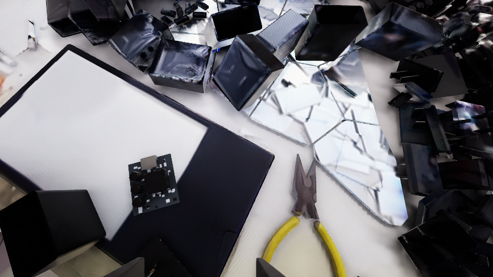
- Lining up with the circuit board @ (160, 184) — what's the left/right and up/down move for the gripper? Round it. Write numbers in words.
- Left by four centimetres, then up by two centimetres.
- For alignment with the work mat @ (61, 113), is a rightward move of the end effector required?
- No.
- To center the gripper on the black adapter shell @ (70, 217), go left or right?
- Left.
- How far is the fingertip position from the shiny flat sheet @ (359, 156)? Round it. Write numbers in words.
- Sixteen centimetres.
- Q: lateral offset of the point at (376, 9) from the end effector's fingertips. Round it. Write numbers in words.
- Right by nineteen centimetres.
